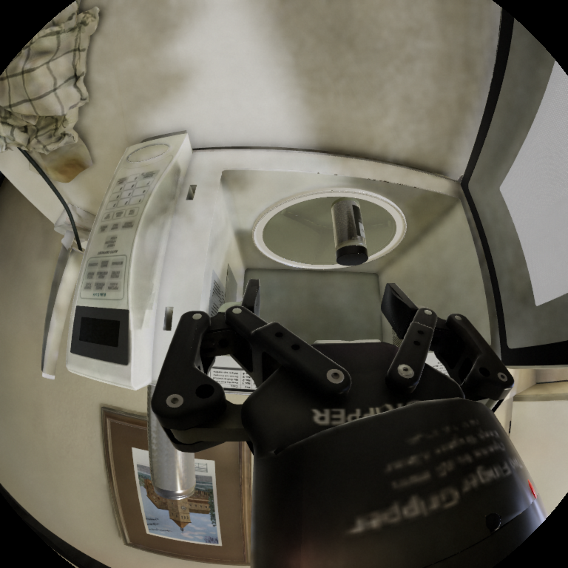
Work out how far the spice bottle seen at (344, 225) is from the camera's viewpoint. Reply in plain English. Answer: The distance between the lens and the spice bottle seen at (344, 225) is 31.4 centimeters.
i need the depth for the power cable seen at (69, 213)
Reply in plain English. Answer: The camera depth at the power cable seen at (69, 213) is 33.0 centimeters.
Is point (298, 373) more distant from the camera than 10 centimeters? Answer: No.
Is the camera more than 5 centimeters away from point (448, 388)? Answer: Yes.
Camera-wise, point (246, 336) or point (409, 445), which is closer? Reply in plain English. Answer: In the comparison between point (246, 336) and point (409, 445), the closer to the camera is point (409, 445).
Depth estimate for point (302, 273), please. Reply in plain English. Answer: From where the picture was taken, point (302, 273) is about 60.3 centimeters away.
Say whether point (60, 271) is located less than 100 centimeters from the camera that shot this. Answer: Yes.
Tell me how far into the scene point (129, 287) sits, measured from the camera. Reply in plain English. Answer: From the lens, point (129, 287) is about 18.6 centimeters away.
